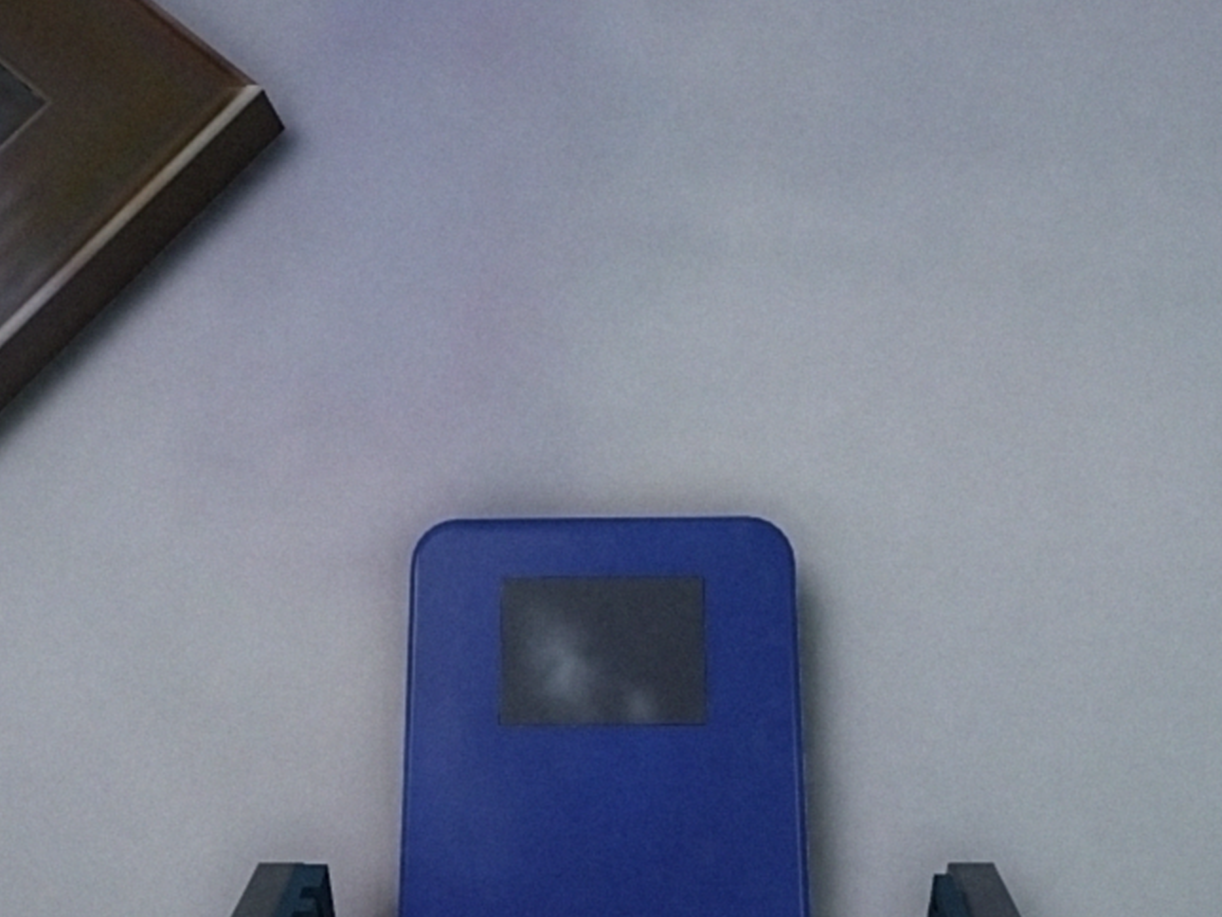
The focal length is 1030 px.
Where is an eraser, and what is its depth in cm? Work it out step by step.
Location: (664, 908)
Edges: (399, 880), (808, 880)
Span in the image = 808 - 399 = 409 px
Actual span ~ 5.4 cm
Depth = focal length * actual span / span in the image = 1030 * 5.4 / 409 = 13.6 cm
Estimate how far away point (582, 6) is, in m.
0.190
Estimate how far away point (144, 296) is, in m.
0.178
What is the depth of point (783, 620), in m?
0.143
